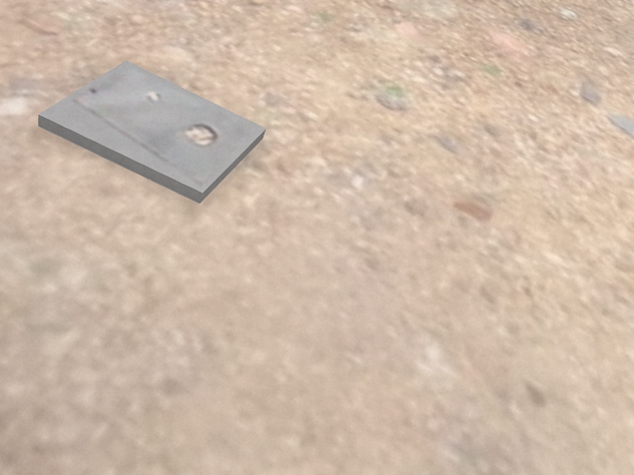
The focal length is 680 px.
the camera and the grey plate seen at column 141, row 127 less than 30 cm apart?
Yes
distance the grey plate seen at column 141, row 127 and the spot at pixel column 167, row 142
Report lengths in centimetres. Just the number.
1.0
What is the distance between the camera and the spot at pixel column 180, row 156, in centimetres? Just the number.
20.3
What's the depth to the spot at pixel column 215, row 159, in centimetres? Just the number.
20.7
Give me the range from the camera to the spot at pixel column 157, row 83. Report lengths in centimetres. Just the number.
22.2
